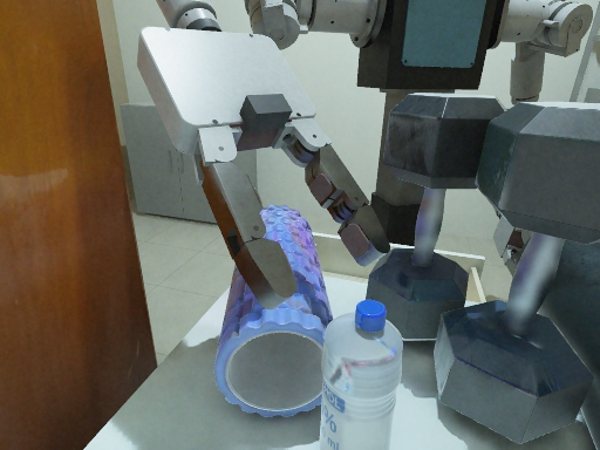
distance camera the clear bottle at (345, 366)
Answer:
0.274 m
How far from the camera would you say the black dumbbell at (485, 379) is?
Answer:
0.351 m
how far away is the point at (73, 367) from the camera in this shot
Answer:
0.543 m
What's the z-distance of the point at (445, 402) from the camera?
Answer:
0.387 m
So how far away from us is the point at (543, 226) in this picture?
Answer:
0.292 m
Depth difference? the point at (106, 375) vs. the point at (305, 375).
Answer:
0.199 m
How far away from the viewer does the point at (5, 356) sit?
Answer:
0.439 m
